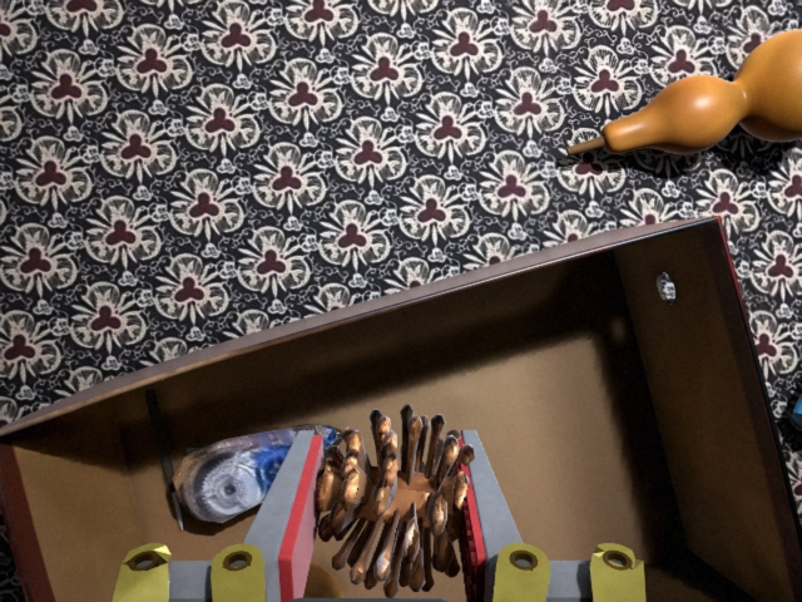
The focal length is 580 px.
Q: How far does the orange-brown gourd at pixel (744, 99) sit to either side of the jaws in mm? Tell me briefly.
A: I'd say 189 mm to the right.
Q: In gripper-forward terms, how far away is the orange-brown gourd from the tips in mm? Tell me briefly.
A: The orange-brown gourd: 166 mm.
